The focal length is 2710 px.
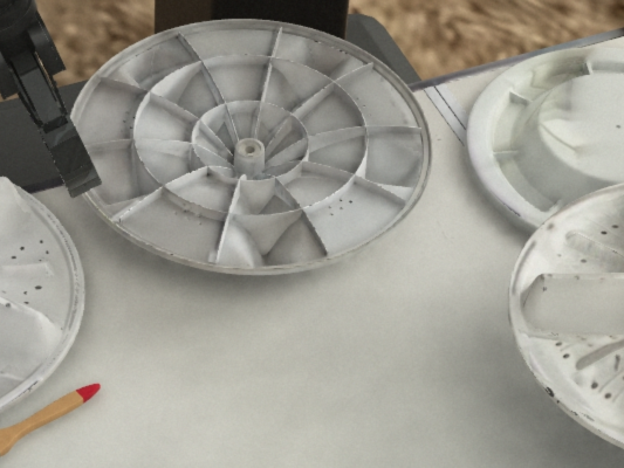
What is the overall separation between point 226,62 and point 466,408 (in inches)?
15.69

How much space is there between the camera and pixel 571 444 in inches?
84.35

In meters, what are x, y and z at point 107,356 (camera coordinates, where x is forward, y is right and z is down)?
(2.180, -0.165, 0.098)

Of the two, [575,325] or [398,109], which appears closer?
[575,325]

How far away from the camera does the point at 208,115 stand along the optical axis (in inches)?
91.06

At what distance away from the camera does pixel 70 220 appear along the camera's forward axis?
2285 millimetres

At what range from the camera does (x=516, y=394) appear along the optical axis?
7.139ft

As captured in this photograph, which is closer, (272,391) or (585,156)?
(272,391)

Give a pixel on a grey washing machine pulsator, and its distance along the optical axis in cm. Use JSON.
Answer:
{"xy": [259, 176], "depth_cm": 229.1}

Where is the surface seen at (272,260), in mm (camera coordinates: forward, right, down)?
(2234, -33, 22)

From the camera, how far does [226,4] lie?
8.564 feet

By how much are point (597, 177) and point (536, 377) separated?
0.31 metres

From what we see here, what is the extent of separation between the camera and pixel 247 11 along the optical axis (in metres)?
2.63

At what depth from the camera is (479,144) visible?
2.36m

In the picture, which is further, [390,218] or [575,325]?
[390,218]

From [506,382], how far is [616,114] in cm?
31.0

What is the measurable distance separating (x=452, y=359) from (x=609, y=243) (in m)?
0.16

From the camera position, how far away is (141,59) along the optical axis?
7.752 feet
